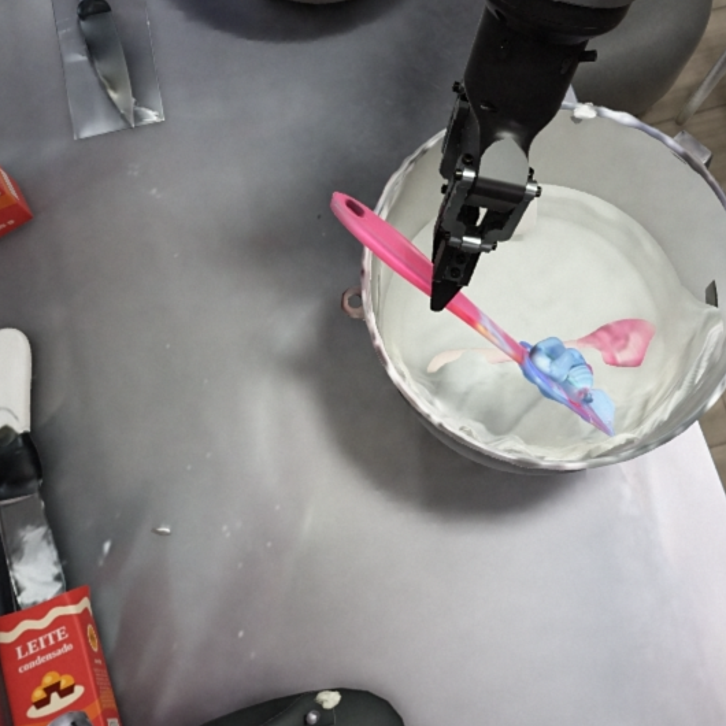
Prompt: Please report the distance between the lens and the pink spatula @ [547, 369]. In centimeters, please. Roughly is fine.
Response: 53 cm.

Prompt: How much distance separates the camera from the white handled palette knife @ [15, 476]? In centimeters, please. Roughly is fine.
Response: 69 cm.

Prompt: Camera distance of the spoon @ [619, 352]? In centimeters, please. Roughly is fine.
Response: 65 cm.

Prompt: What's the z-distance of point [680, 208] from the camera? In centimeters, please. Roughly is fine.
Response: 59 cm.

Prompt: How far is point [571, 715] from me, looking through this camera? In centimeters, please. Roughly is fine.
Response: 64 cm.

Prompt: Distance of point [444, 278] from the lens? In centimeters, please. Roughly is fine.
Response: 47 cm.

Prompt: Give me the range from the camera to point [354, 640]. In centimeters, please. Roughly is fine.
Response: 66 cm.

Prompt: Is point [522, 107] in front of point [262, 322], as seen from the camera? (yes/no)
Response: Yes.

